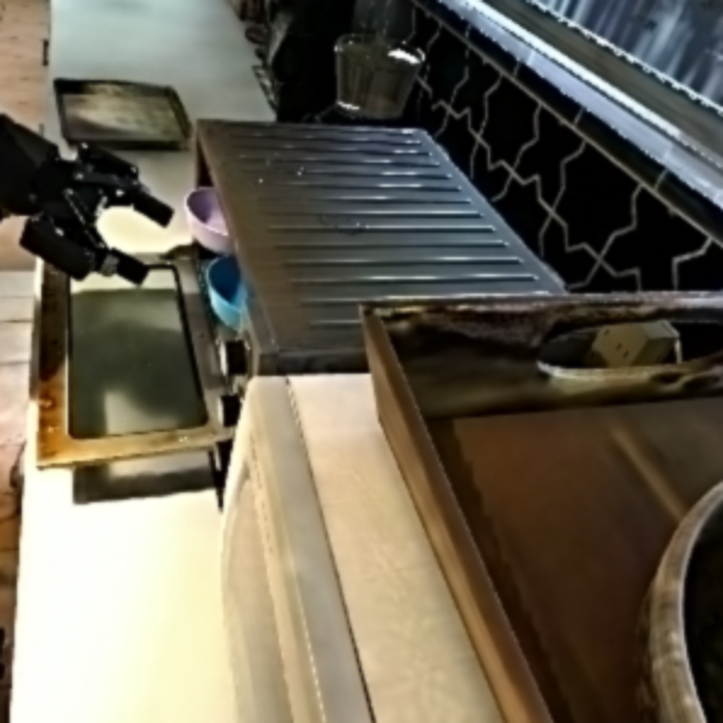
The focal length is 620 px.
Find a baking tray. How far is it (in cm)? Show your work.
Pixel: (141, 105)
Edges: (58, 113), (188, 117)
Span in pixels = √((188 - 58)² + (117 - 113)²) = 130 px
Actual span ≈ 26.2 cm
Depth = focal length × actual span / span in pixels = 620 × 26.2 / 130 = 125.0 cm
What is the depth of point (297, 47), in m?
1.156
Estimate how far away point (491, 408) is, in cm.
35.4
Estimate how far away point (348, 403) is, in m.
0.355
